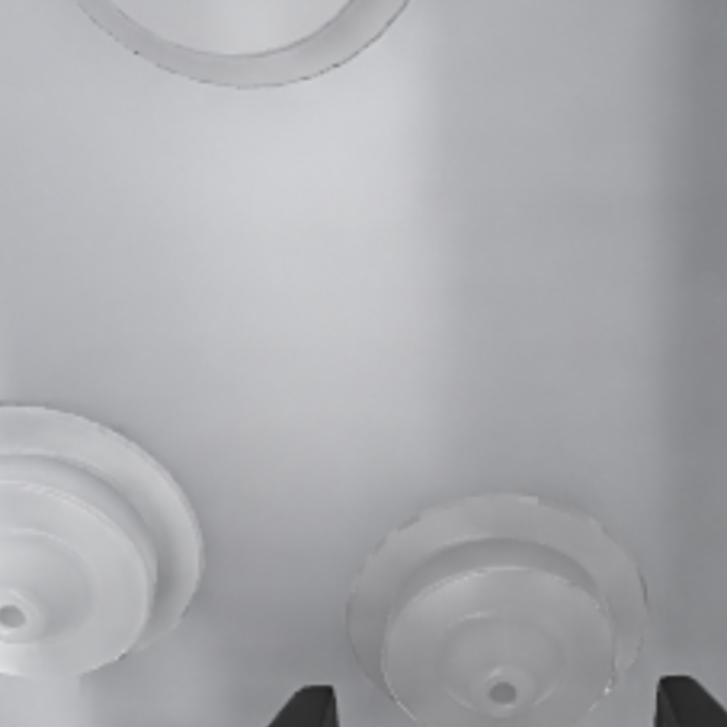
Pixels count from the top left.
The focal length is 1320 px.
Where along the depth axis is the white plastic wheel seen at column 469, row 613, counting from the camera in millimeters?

114 millimetres

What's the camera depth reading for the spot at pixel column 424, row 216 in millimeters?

105 millimetres

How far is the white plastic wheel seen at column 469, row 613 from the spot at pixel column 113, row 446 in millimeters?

33 millimetres

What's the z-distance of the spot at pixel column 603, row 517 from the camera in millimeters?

118 millimetres

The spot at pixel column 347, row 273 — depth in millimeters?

108 millimetres

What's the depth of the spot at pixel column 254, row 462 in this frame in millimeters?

117 millimetres

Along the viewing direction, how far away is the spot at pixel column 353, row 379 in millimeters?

113 millimetres

